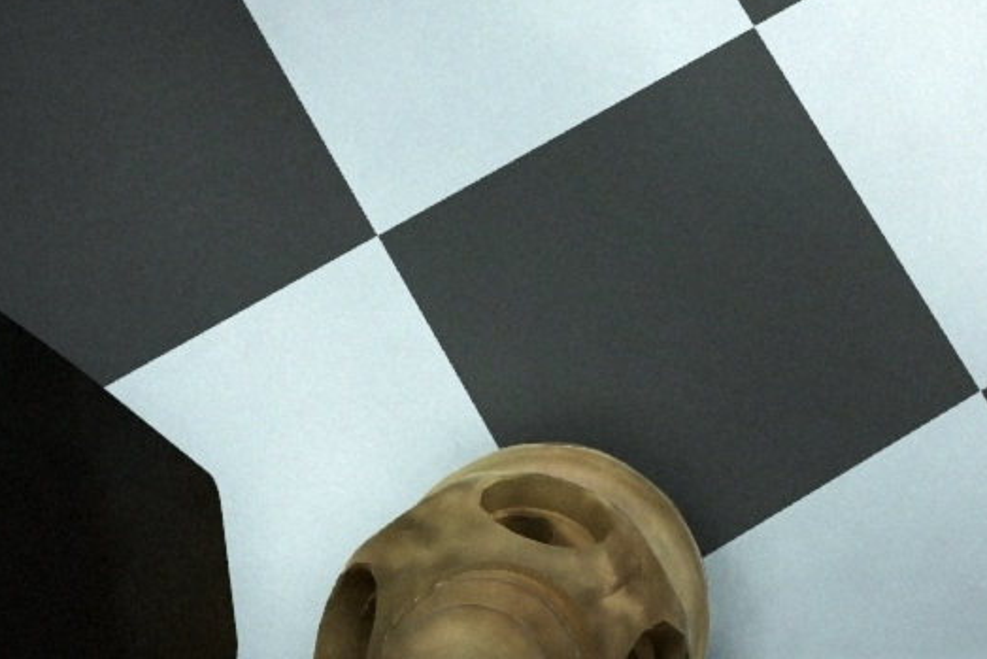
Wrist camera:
tcp to the spot at column 878, row 255 along the approach axis, how far
I'd say 55 millimetres.
Is the arm lined up on the spot at column 244, row 478, give or take 18 millimetres? Write 1 for yes and 0 for no.
0
Suppose you drive the end effector forward by 60 millimetres. Would you still come up short of the spot at column 244, row 478? Write 1 for yes and 0 for no.
0
